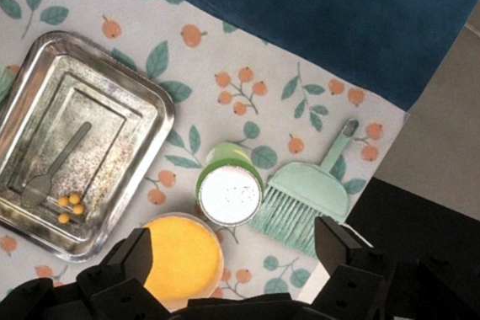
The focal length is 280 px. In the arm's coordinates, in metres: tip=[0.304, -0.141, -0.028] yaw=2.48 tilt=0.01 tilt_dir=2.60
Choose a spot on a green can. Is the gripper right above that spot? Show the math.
Green can: at (226, 189)
Where the gripper would land: (229, 195)
Offset right in the picture ≈ -0.001 m
Offset up in the picture ≈ 0.005 m
Picture right, in the arm's axes = (cos(yaw), sin(yaw)) = (cos(2.48), sin(2.48)) = (-0.789, 0.614)
Picture up, in the arm's axes = (-sin(yaw), cos(yaw)) = (-0.614, -0.789)
Move = offset right × picture right + offset up × picture up = -0.001 × (-0.789, 0.614) + 0.005 × (-0.614, -0.789) = (-0.002, -0.005) m
Target = tip + move = (0.304, -0.141) + (-0.002, -0.005) = (0.302, -0.146) m
Length of the move = √((-0.002)² + (-0.005)²) = 0.005 m
Lined up (within 0.02 m)? 0.005 < 0.02, so yes
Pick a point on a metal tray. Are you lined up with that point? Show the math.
Metal tray: at (72, 76)
Where the gripper would land: (229, 195)
Offset right in the picture ≈ -0.183 m
Offset up in the picture ≈ 0.121 m
Picture right, in the arm's axes = (cos(yaw), sin(yaw)) = (cos(2.48), sin(2.48)) = (-0.789, 0.614)
Picture up, in the arm's axes = (-sin(yaw), cos(yaw)) = (-0.614, -0.789)
Move = offset right × picture right + offset up × picture up = -0.183 × (-0.789, 0.614) + 0.121 × (-0.614, -0.789) = (0.070, -0.208) m
Target = tip + move = (0.304, -0.141) + (0.070, -0.208) = (0.374, -0.349) m
Length of the move = √(0.070² + (-0.208)²) = 0.219 m
Lined up (within 0.02 m)? 0.219 ≥ 0.02, so no
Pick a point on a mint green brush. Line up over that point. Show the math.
Mint green brush: at (288, 176)
Where the gripper would land: (229, 195)
Offset right in the picture ≈ 0.080 m
Offset up in the picture ≈ -0.020 m (measured parallel to the ground, though from here the point appears above the landing spot)
Picture right, in the arm's axes = (cos(yaw), sin(yaw)) = (cos(2.48), sin(2.48)) = (-0.789, 0.614)
Picture up, in the arm's axes = (-sin(yaw), cos(yaw)) = (-0.614, -0.789)
Move = offset right × picture right + offset up × picture up = 0.080 × (-0.789, 0.614) + (-0.020) × (-0.614, -0.789) = (-0.051, 0.065) m
Target = tip + move = (0.304, -0.141) + (-0.051, 0.065) = (0.253, -0.076) m
Length of the move = √((-0.051)² + 0.065²) = 0.083 m
Lined up already (within 0.02 m)? 0.083 ≥ 0.02, so no
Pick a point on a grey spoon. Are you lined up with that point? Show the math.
Grey spoon: at (32, 190)
Where the gripper would land: (229, 195)
Offset right in the picture ≈ -0.252 m
Offset up in the picture ≈ -0.020 m
Picture right, in the arm's axes = (cos(yaw), sin(yaw)) = (cos(2.48), sin(2.48)) = (-0.789, 0.614)
Picture up, in the arm's axes = (-sin(yaw), cos(yaw)) = (-0.614, -0.789)
Move = offset right × picture right + offset up × picture up = -0.252 × (-0.789, 0.614) + (-0.020) × (-0.614, -0.789) = (0.211, -0.139) m
Target = tip + move = (0.304, -0.141) + (0.211, -0.139) = (0.515, -0.280) m
Length of the move = √(0.211² + (-0.139)²) = 0.253 m
Lined up (within 0.02 m)? 0.253 ≥ 0.02, so no
